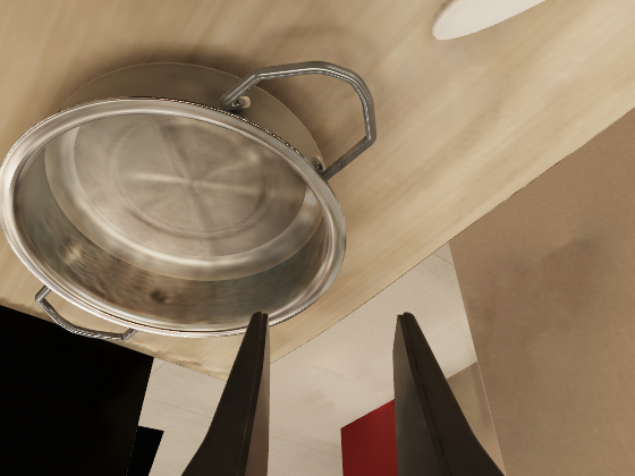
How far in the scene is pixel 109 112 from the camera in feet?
0.390

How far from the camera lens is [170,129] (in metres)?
0.157

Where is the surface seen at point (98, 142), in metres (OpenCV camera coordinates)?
(-0.070, -0.030, 0.160)

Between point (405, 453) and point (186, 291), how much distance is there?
0.123m

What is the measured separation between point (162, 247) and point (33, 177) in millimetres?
58

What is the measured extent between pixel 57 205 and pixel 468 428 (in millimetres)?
148

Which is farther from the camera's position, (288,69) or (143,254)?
(143,254)

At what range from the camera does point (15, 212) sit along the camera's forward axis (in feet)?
0.466

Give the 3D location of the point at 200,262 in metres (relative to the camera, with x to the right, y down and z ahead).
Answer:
(-0.047, 0.010, 0.203)

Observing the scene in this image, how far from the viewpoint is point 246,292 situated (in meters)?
0.193

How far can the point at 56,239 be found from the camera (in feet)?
0.546

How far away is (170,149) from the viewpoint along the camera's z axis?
0.162m

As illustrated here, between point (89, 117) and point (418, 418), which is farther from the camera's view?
point (89, 117)

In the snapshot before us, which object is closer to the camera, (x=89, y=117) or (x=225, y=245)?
(x=89, y=117)

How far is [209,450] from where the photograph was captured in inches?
2.93

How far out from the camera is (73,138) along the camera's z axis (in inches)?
6.27
